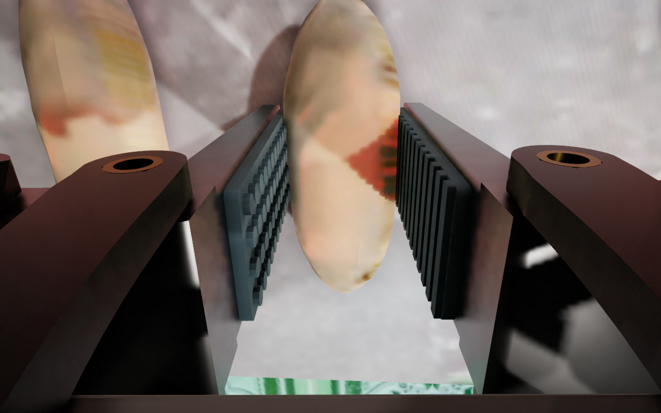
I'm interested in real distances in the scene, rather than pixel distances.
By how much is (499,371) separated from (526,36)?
0.326 ft

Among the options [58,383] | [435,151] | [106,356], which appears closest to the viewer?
[58,383]

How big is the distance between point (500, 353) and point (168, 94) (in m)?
0.11

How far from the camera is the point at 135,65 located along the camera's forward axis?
0.330ft

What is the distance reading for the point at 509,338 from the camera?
46mm

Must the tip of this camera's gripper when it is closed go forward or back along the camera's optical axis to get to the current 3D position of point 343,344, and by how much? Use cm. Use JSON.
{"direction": "forward", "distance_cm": 4.8}

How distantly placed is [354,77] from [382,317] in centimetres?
9.6

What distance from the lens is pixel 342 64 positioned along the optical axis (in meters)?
0.09

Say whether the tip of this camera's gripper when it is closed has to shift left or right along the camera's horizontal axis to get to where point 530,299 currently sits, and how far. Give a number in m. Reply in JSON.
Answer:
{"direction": "right", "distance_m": 0.018}

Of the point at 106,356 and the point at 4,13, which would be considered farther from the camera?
the point at 4,13

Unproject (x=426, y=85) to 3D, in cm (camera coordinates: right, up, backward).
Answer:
(2.8, 3.5, -11.9)

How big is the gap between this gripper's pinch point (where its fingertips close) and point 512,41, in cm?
5.7

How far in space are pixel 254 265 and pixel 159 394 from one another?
0.02 metres

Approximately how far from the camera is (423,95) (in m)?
0.12

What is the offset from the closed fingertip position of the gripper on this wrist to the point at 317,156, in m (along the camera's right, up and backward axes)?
(-0.006, -0.004, 0.017)

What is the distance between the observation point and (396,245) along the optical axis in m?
0.14

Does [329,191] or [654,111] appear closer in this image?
[329,191]

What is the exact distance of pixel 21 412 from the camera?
0.056 ft

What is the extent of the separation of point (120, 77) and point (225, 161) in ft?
0.18

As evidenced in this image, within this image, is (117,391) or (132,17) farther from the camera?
(132,17)

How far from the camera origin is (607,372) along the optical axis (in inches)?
1.89

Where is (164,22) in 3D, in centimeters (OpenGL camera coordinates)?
(-4.6, 5.1, -11.3)

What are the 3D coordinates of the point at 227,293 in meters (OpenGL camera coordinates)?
(-0.014, -0.012, -0.056)

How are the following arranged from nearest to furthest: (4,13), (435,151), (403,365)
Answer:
(435,151)
(4,13)
(403,365)

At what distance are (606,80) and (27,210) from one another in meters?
0.14

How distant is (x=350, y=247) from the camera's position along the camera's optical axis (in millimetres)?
103

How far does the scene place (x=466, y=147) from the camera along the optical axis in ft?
0.22
